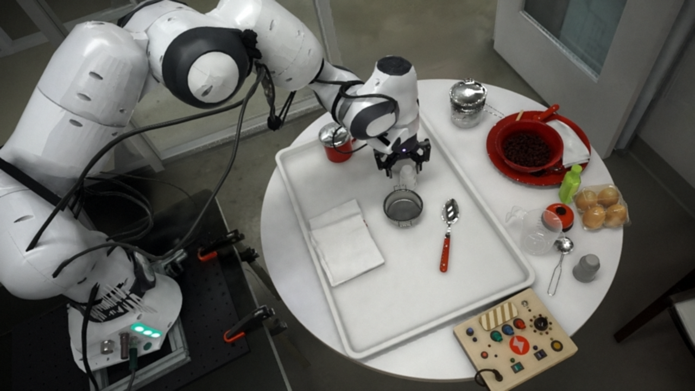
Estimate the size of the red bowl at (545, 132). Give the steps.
Actual span ≈ 16.3 cm
Edges: (495, 145), (563, 145)
Span in the image = 563 - 495 = 68 px
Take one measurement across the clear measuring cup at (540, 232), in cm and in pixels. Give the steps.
Actual span ≈ 9.9 cm
Edges: (525, 209), (550, 247)
Span in the image = √((550 - 525)² + (247 - 209)²) = 45 px
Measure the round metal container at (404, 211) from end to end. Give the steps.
Actual span ≈ 10.0 cm
Edges: (391, 223), (414, 191)
Span in the image = √((414 - 391)² + (223 - 191)²) = 39 px
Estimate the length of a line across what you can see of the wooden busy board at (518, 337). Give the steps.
Actual span ≈ 19.8 cm
Edges: (471, 364), (554, 318)
Span in the image = √((554 - 471)² + (364 - 318)²) = 95 px
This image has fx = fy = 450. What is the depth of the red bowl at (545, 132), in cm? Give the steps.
Depth = focal length · actual span / span in the image = 450 · 16.3 / 68 = 107.9 cm
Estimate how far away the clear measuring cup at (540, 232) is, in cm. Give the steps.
Depth = focal length · actual span / span in the image = 450 · 9.9 / 45 = 99.0 cm
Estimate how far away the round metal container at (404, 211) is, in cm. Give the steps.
Depth = focal length · actual span / span in the image = 450 · 10.0 / 39 = 115.4 cm
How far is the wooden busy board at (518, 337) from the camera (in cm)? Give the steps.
Depth = focal length · actual span / span in the image = 450 · 19.8 / 95 = 93.8 cm
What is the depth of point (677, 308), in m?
1.19
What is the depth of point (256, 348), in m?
0.87
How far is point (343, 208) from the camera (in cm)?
118.5
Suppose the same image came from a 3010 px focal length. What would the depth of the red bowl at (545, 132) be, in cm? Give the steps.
Depth = focal length · actual span / span in the image = 3010 · 16.3 / 68 = 721.5 cm
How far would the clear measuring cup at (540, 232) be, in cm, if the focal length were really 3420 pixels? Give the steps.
Depth = focal length · actual span / span in the image = 3420 · 9.9 / 45 = 752.4 cm
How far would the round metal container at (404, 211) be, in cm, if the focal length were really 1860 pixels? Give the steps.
Depth = focal length · actual span / span in the image = 1860 · 10.0 / 39 = 476.9 cm
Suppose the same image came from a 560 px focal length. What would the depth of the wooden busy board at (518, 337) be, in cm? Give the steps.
Depth = focal length · actual span / span in the image = 560 · 19.8 / 95 = 116.7 cm
